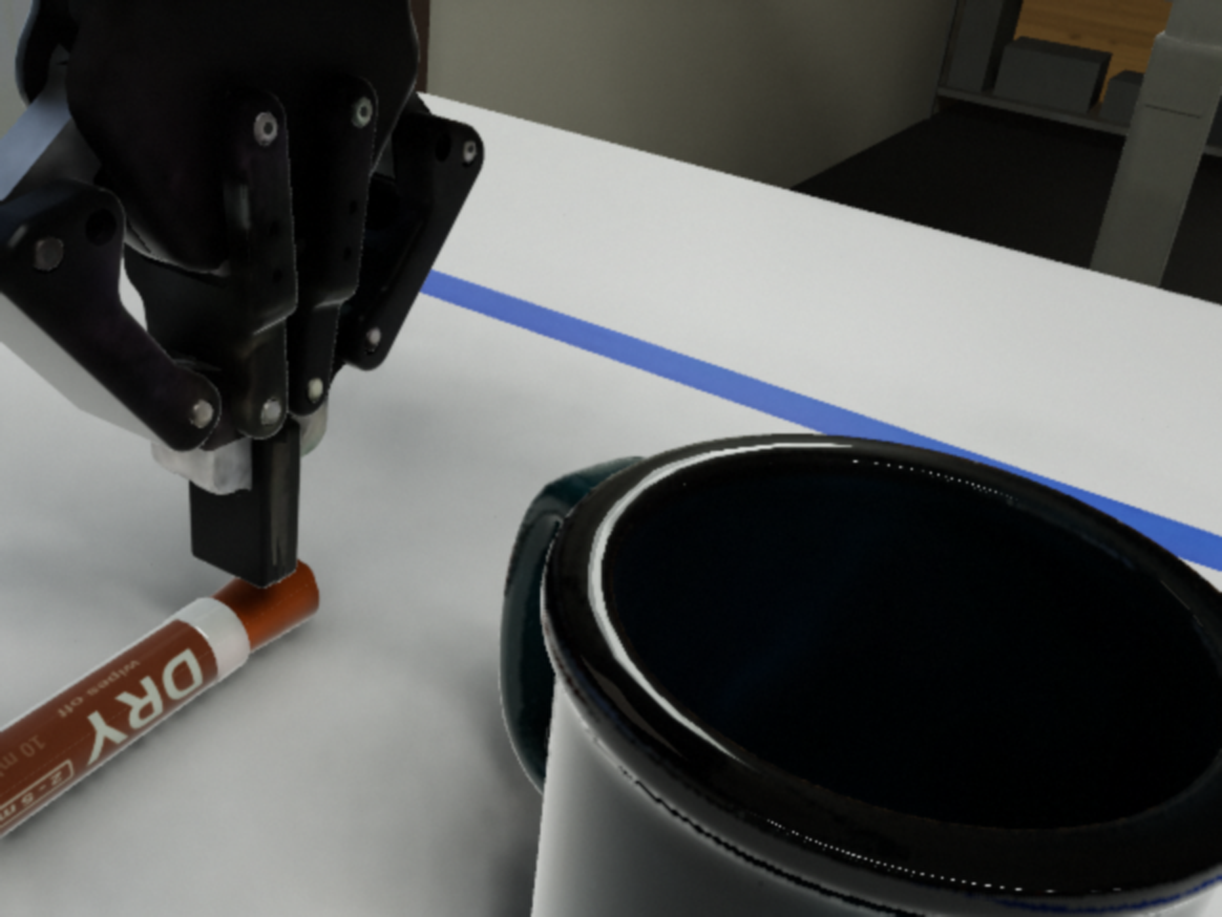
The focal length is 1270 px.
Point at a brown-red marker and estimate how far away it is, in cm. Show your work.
Location: (104, 705)
Opposite edges: (82, 675), (130, 743)
Apparent span = √((130 − 82)² + (743 − 675)²) = 83 px
True span ≈ 1.7 cm
Depth = focal length × true span / apparent span = 1270 × 1.7 / 83 = 26.0 cm
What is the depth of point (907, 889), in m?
0.134
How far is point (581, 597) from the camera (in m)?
0.171
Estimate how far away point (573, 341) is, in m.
0.477
